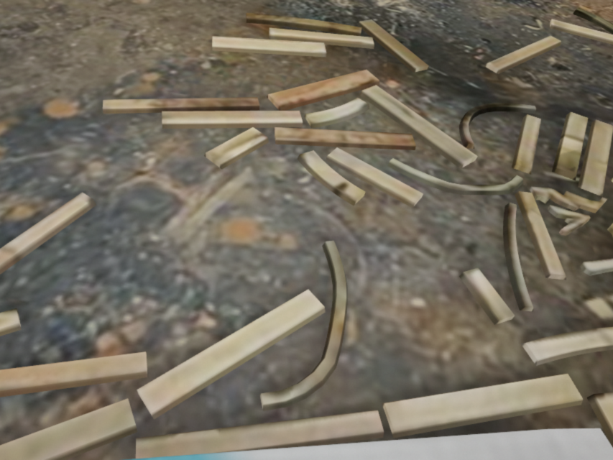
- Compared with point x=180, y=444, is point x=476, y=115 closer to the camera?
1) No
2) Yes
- 1)
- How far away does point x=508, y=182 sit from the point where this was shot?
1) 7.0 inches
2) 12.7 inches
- 1)
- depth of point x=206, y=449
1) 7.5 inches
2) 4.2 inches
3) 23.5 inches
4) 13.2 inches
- 2)
